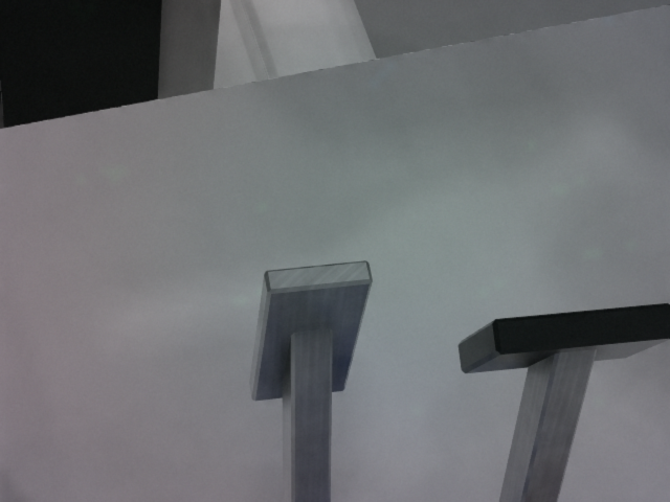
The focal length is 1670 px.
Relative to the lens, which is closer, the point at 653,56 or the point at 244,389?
the point at 244,389

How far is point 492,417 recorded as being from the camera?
21.26 inches

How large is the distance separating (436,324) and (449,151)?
7.3cm

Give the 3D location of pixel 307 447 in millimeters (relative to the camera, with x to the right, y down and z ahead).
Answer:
(-7, 48, 407)

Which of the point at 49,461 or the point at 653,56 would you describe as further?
the point at 653,56

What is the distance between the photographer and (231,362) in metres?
0.540

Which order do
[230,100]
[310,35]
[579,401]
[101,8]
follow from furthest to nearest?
[310,35] > [101,8] > [230,100] > [579,401]

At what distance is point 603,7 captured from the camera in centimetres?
164.1

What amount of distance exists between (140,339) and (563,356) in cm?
20.1

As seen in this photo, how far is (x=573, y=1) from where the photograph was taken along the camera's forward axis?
164.1cm

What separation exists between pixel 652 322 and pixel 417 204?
0.713 feet

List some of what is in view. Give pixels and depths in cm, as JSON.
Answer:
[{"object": "throttle pedal", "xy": [321, 350], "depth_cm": 39.3}, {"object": "brake pedal", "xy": [537, 436], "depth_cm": 39.6}]

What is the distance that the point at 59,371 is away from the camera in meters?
0.531

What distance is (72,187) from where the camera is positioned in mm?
570

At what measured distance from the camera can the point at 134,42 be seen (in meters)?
0.927

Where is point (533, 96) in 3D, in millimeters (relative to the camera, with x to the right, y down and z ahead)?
(73, -57, 614)

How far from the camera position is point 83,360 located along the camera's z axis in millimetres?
535

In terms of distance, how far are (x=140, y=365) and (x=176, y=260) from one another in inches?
1.64
